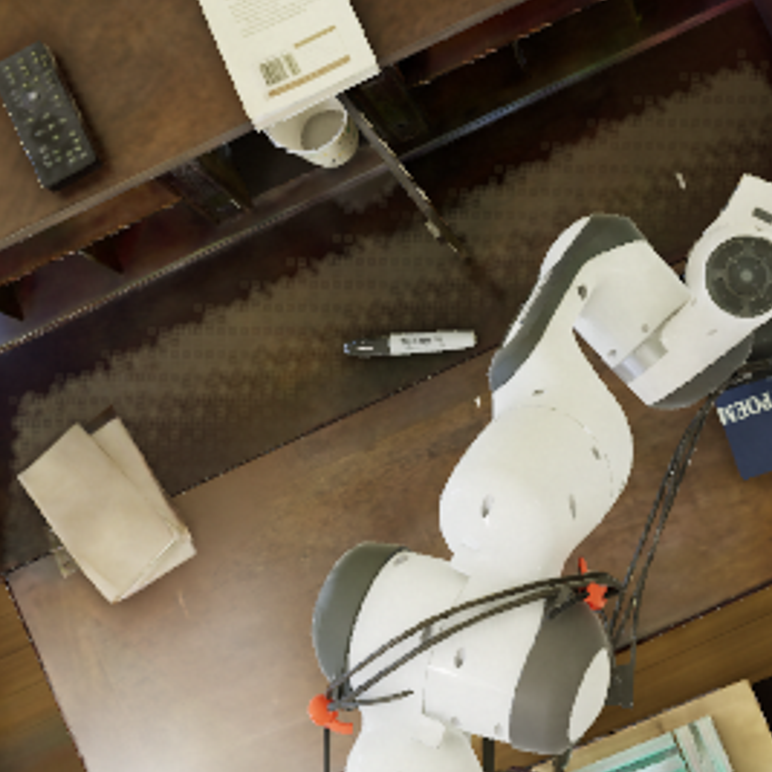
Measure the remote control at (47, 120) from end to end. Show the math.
Real size: about 13.9 cm
Edge pixels: (15, 52), (76, 181)
Size in pixels = sqrt((76 - 15)^2 + (181 - 52)^2) = 143 px
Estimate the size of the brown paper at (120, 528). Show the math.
Real size: about 18.4 cm
Edge pixels: (61, 436), (155, 581)
Size in pixels = sqrt((155 - 61)^2 + (581 - 436)^2) = 173 px
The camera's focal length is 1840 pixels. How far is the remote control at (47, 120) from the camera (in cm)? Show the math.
Distance from the camera = focal length * real size / size in pixels = 1840 * 13.9 / 143 = 178.9 cm
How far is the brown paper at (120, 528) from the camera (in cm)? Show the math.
Distance from the camera = focal length * real size / size in pixels = 1840 * 18.4 / 173 = 195.7 cm
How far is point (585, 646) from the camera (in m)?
1.258
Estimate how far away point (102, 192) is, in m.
1.717
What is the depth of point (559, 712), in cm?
124.3
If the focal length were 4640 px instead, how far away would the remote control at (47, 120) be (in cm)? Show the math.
Distance from the camera = focal length * real size / size in pixels = 4640 * 13.9 / 143 = 451.0 cm
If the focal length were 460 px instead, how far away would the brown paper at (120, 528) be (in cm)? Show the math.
Distance from the camera = focal length * real size / size in pixels = 460 * 18.4 / 173 = 48.9 cm
